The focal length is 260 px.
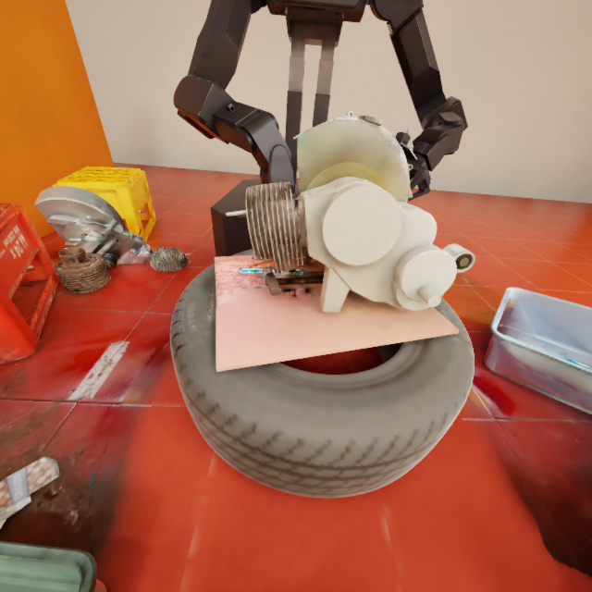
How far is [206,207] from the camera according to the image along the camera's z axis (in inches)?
64.39

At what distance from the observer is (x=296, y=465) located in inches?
13.29

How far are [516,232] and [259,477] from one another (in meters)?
2.160

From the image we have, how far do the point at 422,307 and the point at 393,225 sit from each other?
6.44 inches

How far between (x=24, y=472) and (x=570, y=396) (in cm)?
110.7

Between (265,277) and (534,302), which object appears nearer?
(265,277)

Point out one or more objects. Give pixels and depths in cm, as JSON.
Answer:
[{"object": "engine crankcase", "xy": [363, 182], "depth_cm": 37.6}, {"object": "car tyre", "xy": [318, 446], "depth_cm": 31.5}, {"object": "patterned scrap", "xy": [19, 498], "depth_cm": 40.0}]

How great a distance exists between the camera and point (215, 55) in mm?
646

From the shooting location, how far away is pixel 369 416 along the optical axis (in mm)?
333

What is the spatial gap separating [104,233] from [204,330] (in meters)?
0.707

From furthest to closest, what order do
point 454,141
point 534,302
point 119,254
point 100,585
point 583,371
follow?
point 119,254, point 534,302, point 454,141, point 583,371, point 100,585

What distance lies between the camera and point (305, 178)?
1.474 ft

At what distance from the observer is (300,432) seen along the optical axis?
12.50 inches

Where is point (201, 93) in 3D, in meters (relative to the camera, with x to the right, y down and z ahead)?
(-0.212, -0.451, 0.571)

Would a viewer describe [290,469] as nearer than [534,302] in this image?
Yes

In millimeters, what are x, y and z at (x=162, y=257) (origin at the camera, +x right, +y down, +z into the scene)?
(-521, -149, 996)

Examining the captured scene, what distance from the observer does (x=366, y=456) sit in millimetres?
324

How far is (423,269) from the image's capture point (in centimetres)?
40.6
